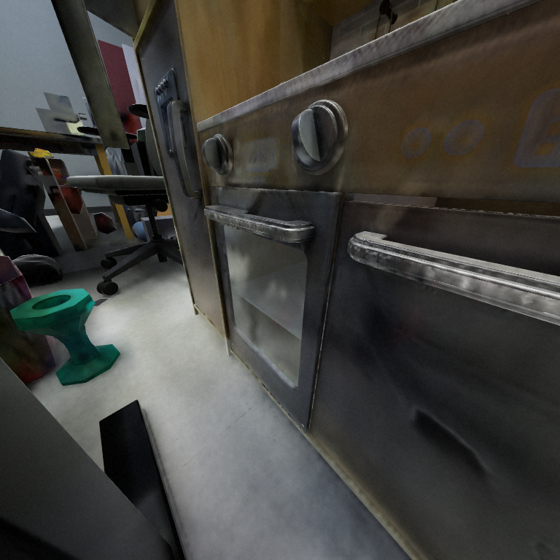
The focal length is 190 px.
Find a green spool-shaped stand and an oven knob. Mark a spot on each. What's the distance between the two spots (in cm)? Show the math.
Green spool-shaped stand: at (60, 305), depth ≈ 44.8 cm
Oven knob: at (318, 125), depth ≈ 17.0 cm
Gap across the image ≈ 57.7 cm
Depth gap = 44.8 - 17.0 = 27.8 cm
Straight-line distance = √(gap across the image² + depth gap²) = √(57.7² + 27.8²) = 64.0 cm
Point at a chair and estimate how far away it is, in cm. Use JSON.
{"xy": [127, 186], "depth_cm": 74.0}
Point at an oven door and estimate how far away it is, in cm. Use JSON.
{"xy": [268, 242], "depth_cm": 30.5}
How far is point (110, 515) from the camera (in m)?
0.138
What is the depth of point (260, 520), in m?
0.305
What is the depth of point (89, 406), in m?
0.456
